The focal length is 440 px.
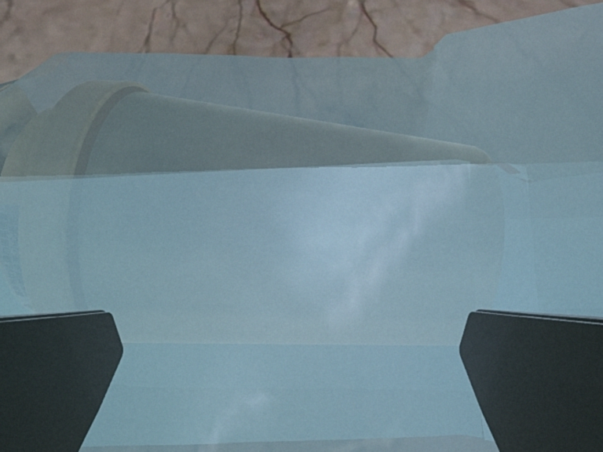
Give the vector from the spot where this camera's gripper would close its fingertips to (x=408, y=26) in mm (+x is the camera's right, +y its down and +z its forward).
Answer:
(64, -136, 162)

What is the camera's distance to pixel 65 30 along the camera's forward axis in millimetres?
277

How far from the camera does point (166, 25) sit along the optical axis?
270 mm

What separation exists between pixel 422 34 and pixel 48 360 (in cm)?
24.6

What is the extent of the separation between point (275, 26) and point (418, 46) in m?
0.09

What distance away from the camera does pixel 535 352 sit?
6.2 centimetres

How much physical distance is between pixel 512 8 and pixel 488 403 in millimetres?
248

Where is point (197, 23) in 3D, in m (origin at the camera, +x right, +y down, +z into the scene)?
(-0.064, -0.125, 0.268)

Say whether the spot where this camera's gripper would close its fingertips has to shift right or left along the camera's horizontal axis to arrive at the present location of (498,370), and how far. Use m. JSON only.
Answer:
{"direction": "right", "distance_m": 0.035}

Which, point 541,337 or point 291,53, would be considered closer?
point 541,337

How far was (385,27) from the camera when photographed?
0.25m

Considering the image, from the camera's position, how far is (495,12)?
0.25m

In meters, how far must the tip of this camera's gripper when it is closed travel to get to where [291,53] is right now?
0.20

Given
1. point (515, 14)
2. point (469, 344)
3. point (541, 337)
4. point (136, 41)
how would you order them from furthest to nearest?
point (136, 41) > point (515, 14) > point (469, 344) > point (541, 337)

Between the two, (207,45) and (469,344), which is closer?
(469,344)

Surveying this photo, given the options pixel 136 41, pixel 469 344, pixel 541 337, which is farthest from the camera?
pixel 136 41

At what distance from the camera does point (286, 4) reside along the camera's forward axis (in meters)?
0.27

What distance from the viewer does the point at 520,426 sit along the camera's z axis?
6.7cm

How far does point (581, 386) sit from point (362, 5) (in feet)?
0.84

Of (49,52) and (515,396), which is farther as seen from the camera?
(49,52)

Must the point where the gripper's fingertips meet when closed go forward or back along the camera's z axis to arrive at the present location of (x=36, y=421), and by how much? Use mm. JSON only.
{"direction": "back", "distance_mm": 26}

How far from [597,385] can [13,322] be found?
0.07 m

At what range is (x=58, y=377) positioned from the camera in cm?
6.7

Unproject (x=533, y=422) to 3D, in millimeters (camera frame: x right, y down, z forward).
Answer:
(34, 28, 63)

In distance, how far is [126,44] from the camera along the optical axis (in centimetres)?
26.6

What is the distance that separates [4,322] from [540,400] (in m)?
0.07

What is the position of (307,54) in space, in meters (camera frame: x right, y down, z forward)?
(0.003, -0.098, 0.249)
